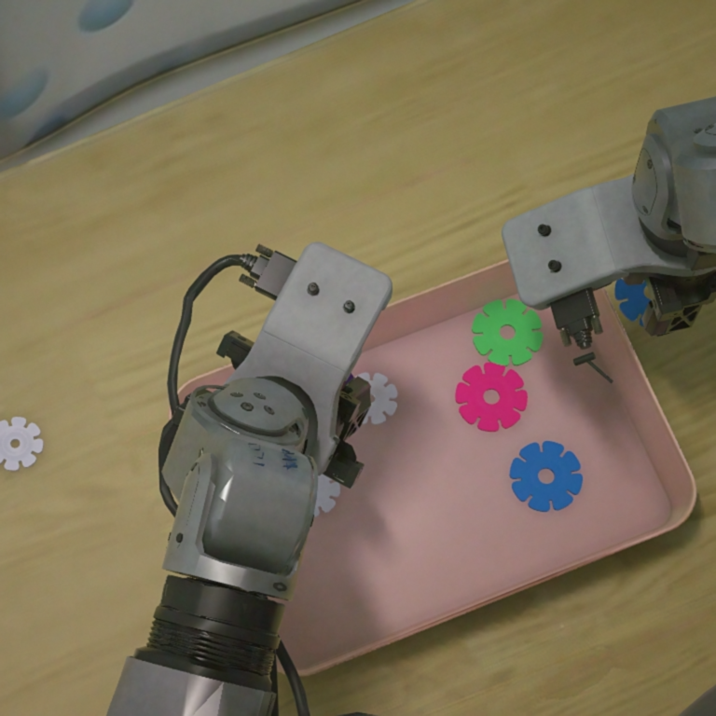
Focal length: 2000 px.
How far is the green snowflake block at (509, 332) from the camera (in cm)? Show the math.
Actual size ≈ 4.0 cm
Edge pixels: (472, 332), (541, 332)
Apparent size = 541 − 472 = 69 px
Depth = focal length × actual size / apparent size = 2000 × 4.0 / 69 = 115.9 cm
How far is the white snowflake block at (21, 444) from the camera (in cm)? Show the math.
Actual size ≈ 2.6 cm
Edge pixels: (21, 417), (21, 461)
Apparent size = 461 − 417 = 44 px
Depth = focal length × actual size / apparent size = 2000 × 2.6 / 44 = 118.2 cm
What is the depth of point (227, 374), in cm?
113.2
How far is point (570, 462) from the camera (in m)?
1.151
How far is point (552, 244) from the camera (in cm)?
102.0
